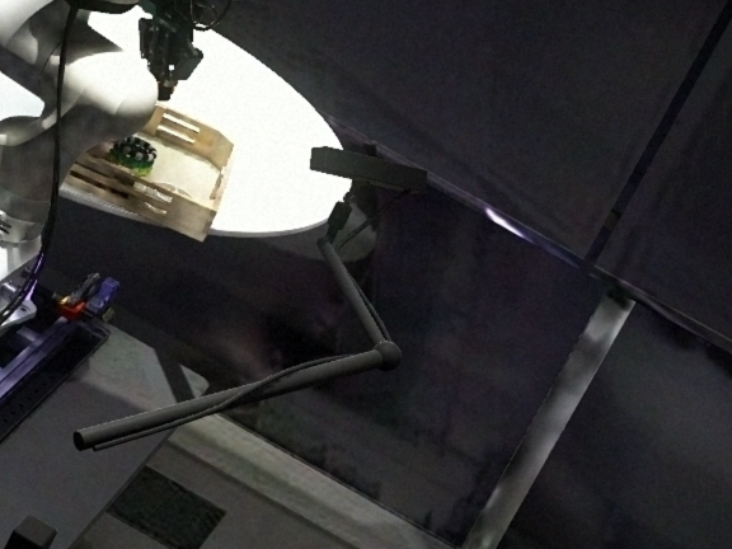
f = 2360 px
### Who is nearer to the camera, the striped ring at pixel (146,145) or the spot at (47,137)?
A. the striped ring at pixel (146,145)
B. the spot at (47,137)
B.

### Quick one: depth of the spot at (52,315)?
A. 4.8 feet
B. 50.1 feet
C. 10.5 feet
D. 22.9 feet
C.

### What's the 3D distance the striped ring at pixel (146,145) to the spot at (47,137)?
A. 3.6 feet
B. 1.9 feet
B.

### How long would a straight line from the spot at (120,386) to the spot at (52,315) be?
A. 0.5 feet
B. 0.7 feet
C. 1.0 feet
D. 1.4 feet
A.

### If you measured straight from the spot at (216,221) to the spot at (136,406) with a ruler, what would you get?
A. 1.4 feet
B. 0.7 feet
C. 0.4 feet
A.

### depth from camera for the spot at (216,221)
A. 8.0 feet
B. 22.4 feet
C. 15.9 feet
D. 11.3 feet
D.

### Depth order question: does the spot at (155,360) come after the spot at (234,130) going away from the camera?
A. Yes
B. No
B.

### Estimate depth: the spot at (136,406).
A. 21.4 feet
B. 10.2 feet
B.

